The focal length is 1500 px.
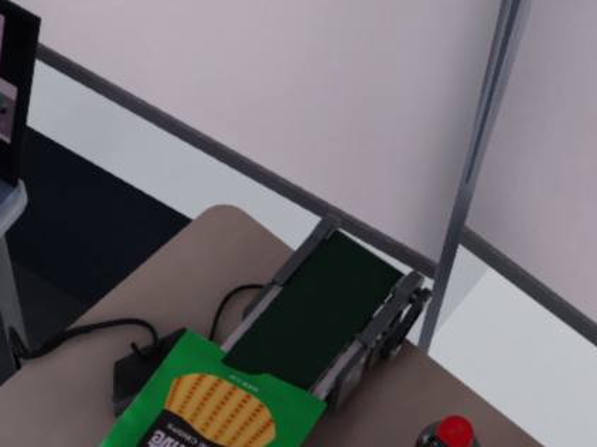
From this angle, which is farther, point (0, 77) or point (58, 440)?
point (0, 77)

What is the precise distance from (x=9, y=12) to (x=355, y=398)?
55.3 cm

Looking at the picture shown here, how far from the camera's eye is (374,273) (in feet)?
4.659

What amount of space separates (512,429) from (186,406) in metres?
0.324

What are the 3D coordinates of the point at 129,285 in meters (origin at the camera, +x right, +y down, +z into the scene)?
(-0.168, 0.061, 1.487)

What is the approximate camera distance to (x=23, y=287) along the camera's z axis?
2.356 m

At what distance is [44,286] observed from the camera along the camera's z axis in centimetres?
235.9

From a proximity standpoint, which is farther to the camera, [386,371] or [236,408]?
[386,371]

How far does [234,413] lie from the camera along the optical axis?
1.320 meters

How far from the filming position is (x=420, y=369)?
1.456m

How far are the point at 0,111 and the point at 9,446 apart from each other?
44.0 centimetres

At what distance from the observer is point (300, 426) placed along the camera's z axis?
4.346 ft

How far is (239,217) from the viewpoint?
5.036ft

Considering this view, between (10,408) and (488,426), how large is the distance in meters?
0.453

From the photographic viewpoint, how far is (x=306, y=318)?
1391mm

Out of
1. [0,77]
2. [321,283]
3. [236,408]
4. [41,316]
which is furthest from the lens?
[41,316]

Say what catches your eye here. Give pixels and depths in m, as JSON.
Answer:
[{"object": "green conveyor", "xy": [314, 338], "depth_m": 1.381}, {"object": "black cable", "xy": [54, 343], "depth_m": 1.444}, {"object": "green chip bag", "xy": [212, 416], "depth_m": 1.316}]

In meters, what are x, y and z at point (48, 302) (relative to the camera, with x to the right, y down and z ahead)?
(-0.390, 0.123, 2.346)
